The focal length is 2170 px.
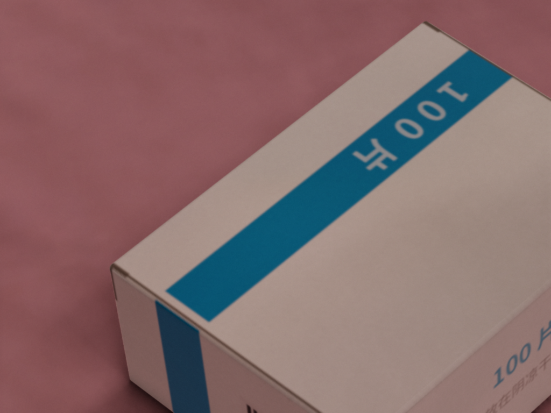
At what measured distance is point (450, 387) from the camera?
1.800ft

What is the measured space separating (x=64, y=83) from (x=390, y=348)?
0.194 m

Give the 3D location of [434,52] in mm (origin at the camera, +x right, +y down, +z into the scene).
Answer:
(46, -44, 626)

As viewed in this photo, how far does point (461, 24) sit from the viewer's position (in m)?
0.706

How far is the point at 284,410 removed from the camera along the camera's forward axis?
21.59 inches

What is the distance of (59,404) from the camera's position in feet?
1.992

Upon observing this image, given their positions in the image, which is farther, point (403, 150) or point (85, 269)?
point (85, 269)

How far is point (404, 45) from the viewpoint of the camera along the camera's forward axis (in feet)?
2.064

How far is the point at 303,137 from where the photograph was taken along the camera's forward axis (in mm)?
606

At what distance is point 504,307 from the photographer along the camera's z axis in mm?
557

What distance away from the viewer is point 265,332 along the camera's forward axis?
1.827 feet

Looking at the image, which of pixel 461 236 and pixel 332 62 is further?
pixel 332 62

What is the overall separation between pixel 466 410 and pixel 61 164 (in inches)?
6.85

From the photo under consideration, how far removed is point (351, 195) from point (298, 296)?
3.9cm

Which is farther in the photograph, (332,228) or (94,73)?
(94,73)

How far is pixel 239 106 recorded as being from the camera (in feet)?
2.252

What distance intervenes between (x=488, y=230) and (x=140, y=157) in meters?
0.140

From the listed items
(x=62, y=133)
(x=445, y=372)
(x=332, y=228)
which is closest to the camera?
(x=445, y=372)

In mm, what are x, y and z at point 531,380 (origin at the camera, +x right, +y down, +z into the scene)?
(69, 47, 583)

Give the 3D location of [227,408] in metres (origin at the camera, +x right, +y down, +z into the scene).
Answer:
(-0.013, 0.053, 0.573)

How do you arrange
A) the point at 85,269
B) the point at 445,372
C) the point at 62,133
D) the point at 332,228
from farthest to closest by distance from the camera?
the point at 62,133, the point at 85,269, the point at 332,228, the point at 445,372

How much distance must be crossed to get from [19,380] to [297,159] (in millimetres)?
101

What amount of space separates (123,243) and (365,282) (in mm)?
107
